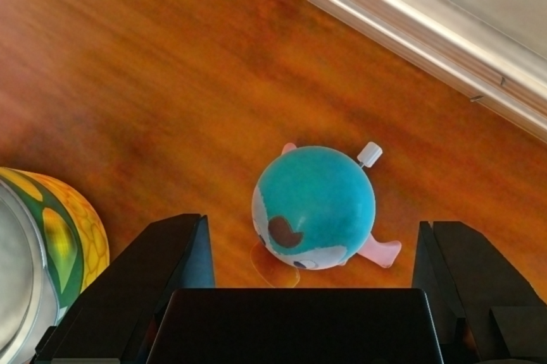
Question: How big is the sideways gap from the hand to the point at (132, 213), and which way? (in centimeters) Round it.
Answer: Left 7 centimeters

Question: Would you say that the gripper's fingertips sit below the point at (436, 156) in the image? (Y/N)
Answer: Y

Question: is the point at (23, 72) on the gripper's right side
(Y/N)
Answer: N

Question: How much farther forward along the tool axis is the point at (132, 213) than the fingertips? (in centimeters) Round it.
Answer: 6 centimeters

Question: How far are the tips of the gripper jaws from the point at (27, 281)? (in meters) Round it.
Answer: 0.08 meters

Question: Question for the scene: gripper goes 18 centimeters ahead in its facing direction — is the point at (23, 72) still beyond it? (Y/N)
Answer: N

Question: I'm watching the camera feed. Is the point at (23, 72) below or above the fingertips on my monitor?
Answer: Above

